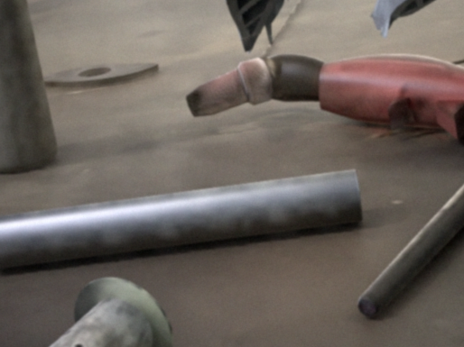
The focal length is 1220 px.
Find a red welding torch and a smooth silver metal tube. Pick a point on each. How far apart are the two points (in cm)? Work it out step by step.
Red welding torch: pixel (385, 93), depth ≈ 61.9 cm
Smooth silver metal tube: pixel (272, 197), depth ≈ 50.4 cm
Offset across the image ≈ 7.5 cm
Depth offset = 61.9 - 50.4 = 11.5 cm
Distance = √(offset across the image² + depth offset²) = √(7.5² + 11.5²) = 13.7 cm
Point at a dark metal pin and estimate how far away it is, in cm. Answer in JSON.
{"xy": [451, 217], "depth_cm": 48.0}
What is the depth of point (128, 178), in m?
0.612
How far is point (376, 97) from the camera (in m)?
0.623
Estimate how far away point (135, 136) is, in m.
0.680
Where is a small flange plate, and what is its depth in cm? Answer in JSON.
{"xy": [67, 79], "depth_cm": 80.9}
